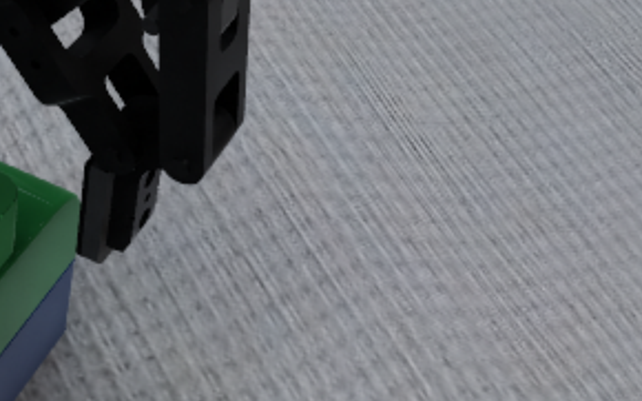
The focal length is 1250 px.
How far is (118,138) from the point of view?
0.308 m

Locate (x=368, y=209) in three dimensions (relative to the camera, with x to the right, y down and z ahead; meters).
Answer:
(0.019, 0.004, 0.503)

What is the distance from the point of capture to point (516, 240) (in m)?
0.509

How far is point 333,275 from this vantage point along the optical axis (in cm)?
47.3

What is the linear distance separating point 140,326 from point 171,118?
15.4 cm

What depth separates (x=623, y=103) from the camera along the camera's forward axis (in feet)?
1.942

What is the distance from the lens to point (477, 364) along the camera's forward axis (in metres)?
0.457

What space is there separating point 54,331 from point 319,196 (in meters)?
0.131

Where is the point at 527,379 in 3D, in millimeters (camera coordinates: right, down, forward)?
(76, 66, 457)

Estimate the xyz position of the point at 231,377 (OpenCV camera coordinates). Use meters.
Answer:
(-0.030, 0.060, 0.429)

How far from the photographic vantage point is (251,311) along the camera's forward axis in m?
0.452

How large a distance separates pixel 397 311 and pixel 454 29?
19.0cm

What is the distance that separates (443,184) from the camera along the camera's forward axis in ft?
1.717

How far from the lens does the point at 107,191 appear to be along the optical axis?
1.064 feet

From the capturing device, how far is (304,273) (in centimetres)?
47.0
